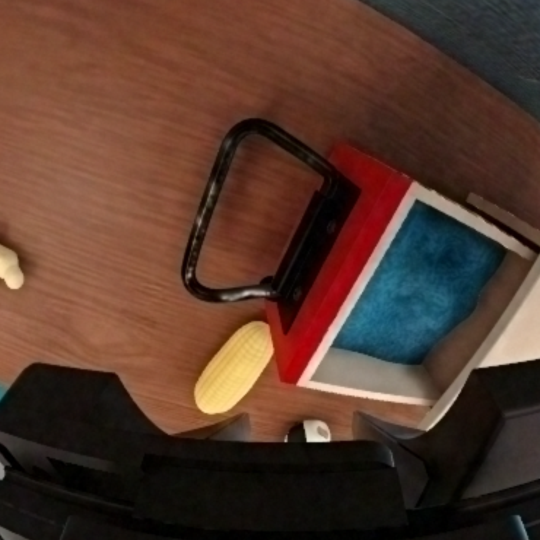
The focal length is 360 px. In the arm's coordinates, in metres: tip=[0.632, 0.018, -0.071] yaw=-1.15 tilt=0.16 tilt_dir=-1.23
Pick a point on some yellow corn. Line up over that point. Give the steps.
Yellow corn: pixel (243, 362)
Going straight down, the gripper lands at: (291, 377)
Offset right in the picture ≈ -0.026 m
Offset up in the picture ≈ -0.036 m (measured in the arm's xy plane; from this camera angle, the point appears above the landing spot)
Picture right, in the arm's axes = (cos(yaw), sin(yaw)) = (cos(-1.15), sin(-1.15)) = (0.408, -0.913)
Picture up, in the arm's axes = (-sin(yaw), cos(yaw)) = (0.913, 0.408)
Move = offset right × picture right + offset up × picture up = -0.026 × (0.408, -0.913) + (-0.036) × (0.913, 0.408) = (-0.043, 0.009) m
New position = tip + move = (0.632, 0.018) + (-0.043, 0.009) = (0.589, 0.027) m
Length of the move = √((-0.043)² + 0.009²) = 0.044 m
Lined up before moving (within 0.02 m)? 0.044 ≥ 0.02, so no
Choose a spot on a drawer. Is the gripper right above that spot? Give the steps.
Drawer: pixel (336, 260)
Going straight down, the gripper lands at: (291, 377)
Offset right in the picture ≈ 0.023 m
Offset up in the picture ≈ 0.060 m
Picture right, in the arm's axes = (cos(yaw), sin(yaw)) = (cos(-1.15), sin(-1.15)) = (0.408, -0.913)
Picture up, in the arm's axes = (-sin(yaw), cos(yaw)) = (0.913, 0.408)
Move = offset right × picture right + offset up × picture up = 0.023 × (0.408, -0.913) + 0.060 × (0.913, 0.408) = (0.064, 0.003) m
New position = tip + move = (0.632, 0.018) + (0.064, 0.003) = (0.696, 0.021) m
Length of the move = √(0.064² + 0.003²) = 0.064 m
Lined up (within 0.02 m)? 0.064 ≥ 0.02, so no
